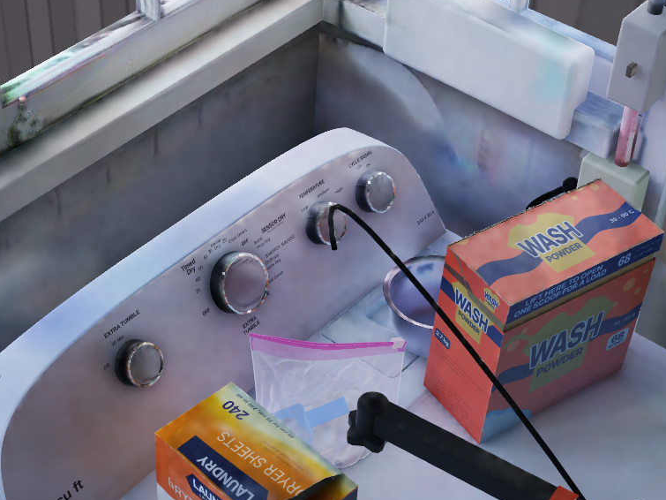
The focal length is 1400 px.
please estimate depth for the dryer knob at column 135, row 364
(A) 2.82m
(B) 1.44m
B

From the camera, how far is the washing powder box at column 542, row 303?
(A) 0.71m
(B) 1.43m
B

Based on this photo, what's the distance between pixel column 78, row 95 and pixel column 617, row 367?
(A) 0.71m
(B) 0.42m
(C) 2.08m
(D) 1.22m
A

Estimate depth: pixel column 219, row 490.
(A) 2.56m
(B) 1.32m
B

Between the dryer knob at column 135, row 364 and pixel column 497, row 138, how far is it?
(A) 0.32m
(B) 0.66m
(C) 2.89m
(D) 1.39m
B

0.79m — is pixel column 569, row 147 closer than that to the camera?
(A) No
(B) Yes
A

